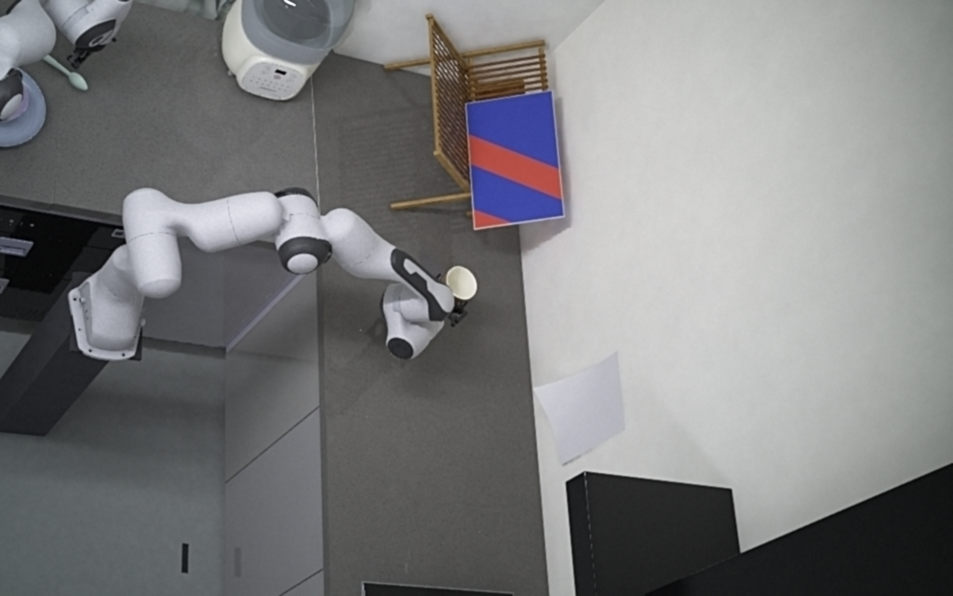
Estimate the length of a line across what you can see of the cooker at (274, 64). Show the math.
True size ≈ 25.3 cm
Edge pixels: (223, 31), (304, 84)
Size in pixels = sqrt((304 - 223)^2 + (84 - 31)^2) = 97 px
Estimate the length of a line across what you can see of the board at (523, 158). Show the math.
True size ≈ 24.5 cm
Edge pixels: (469, 164), (559, 155)
Size in pixels = sqrt((559 - 469)^2 + (164 - 155)^2) = 90 px
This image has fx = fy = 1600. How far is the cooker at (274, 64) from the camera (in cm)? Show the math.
Depth = focal length * true size / size in pixels = 1600 * 25.3 / 97 = 417.3 cm
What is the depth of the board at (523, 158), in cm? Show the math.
Depth = focal length * true size / size in pixels = 1600 * 24.5 / 90 = 435.6 cm
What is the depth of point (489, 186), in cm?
426.5
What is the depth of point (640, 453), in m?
3.820
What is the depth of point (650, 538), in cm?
332.4
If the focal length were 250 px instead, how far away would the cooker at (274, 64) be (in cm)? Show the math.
Depth = focal length * true size / size in pixels = 250 * 25.3 / 97 = 65.2 cm
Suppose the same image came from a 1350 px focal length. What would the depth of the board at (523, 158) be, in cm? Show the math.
Depth = focal length * true size / size in pixels = 1350 * 24.5 / 90 = 367.5 cm
